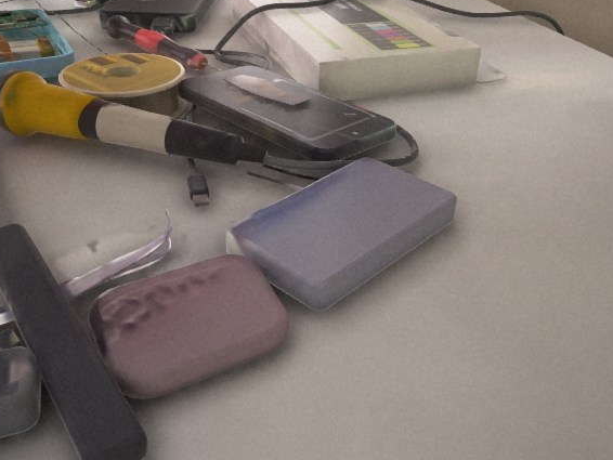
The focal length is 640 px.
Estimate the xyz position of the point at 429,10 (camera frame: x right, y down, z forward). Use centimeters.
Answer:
(10.7, -19.1, 55.3)

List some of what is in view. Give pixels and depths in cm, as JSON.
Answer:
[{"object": "white screwdriver box", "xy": [382, 37], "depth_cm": 39.6}, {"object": "tweezers", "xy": [69, 286], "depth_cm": 21.5}, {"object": "black phone", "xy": [298, 122], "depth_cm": 31.1}, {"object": "pink rounded block", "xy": [183, 347], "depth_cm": 18.8}]

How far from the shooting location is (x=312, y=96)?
34.3 centimetres

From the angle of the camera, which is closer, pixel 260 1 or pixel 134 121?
pixel 134 121

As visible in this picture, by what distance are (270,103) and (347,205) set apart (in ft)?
0.34

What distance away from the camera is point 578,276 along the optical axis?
234mm

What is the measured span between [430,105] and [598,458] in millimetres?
241

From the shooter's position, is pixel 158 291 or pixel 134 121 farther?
pixel 134 121

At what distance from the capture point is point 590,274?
0.771 feet

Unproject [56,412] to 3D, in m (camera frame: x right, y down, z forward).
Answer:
(-0.068, 0.050, 0.179)

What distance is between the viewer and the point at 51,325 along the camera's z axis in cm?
19.1

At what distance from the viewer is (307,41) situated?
0.39m

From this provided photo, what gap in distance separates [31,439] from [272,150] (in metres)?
0.18

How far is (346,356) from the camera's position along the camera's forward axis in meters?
0.20

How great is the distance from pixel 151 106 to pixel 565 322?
0.22 m

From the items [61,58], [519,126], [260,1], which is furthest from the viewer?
[260,1]

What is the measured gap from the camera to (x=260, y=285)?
0.21 meters

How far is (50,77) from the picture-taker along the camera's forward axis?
1.291 feet
